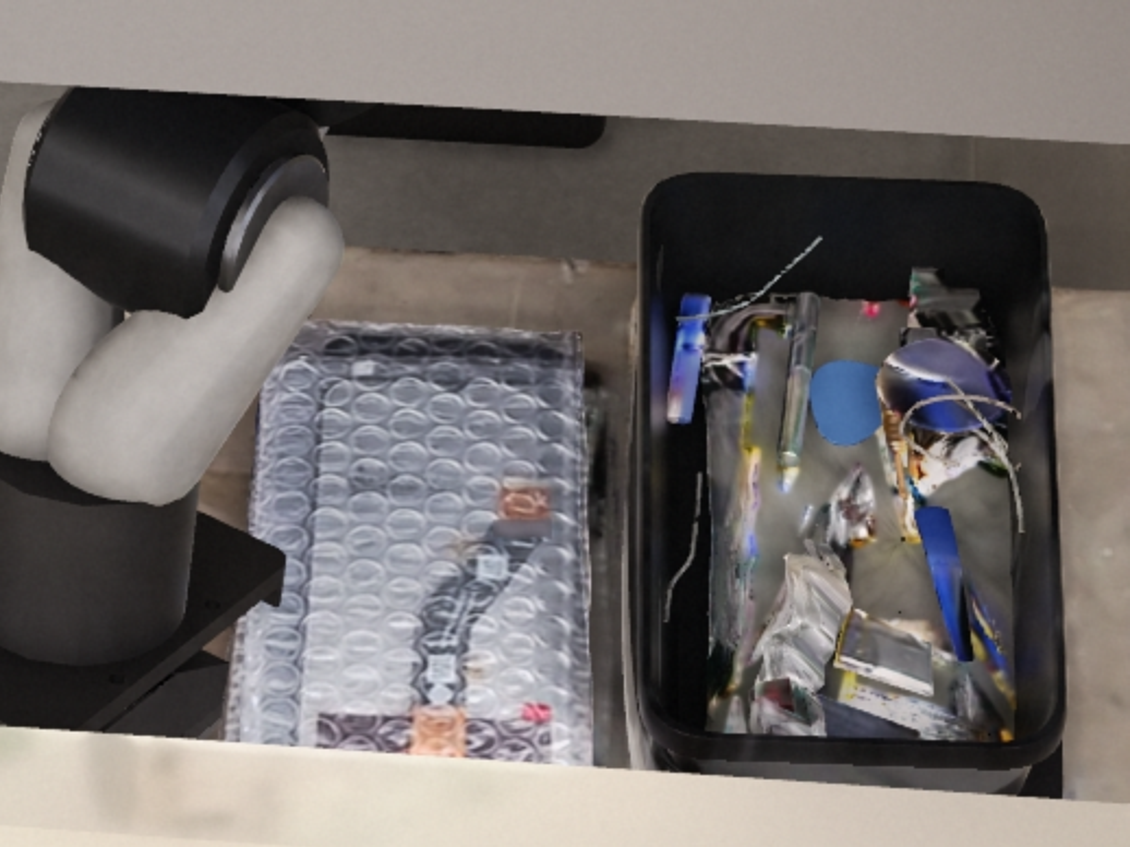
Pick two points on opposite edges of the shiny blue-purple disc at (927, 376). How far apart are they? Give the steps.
Actual size: about 3.6 cm
Endpoints: (877, 384), (1003, 366)
Apparent size = sqrt((1003 - 877)^2 + (384 - 366)^2) = 127 px
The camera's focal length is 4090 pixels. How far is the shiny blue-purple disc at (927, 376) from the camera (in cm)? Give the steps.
Depth = focal length * actual size / apparent size = 4090 * 3.6 / 127 = 115.9 cm
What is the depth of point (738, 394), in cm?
115.9
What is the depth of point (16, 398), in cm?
93.4
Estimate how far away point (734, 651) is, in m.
1.104
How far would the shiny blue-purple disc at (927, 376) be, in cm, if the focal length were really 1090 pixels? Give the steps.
Depth = focal length * actual size / apparent size = 1090 * 3.6 / 127 = 30.9 cm
